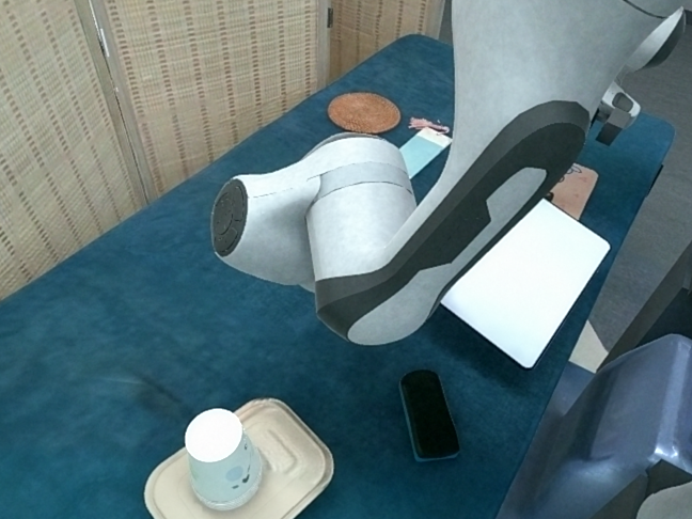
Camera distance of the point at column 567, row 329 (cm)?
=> 79.5 centimetres.
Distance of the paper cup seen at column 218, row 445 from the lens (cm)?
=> 49.6 centimetres.
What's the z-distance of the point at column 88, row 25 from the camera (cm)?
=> 94.1 centimetres.
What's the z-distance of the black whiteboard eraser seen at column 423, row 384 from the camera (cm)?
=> 68.7 centimetres.
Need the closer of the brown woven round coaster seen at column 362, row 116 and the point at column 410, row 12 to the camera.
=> The brown woven round coaster seen at column 362, row 116.
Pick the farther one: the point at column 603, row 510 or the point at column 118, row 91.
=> The point at column 118, row 91.
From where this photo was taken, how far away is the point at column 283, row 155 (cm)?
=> 104.1 centimetres.
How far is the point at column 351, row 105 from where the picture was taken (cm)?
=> 116.8 centimetres.
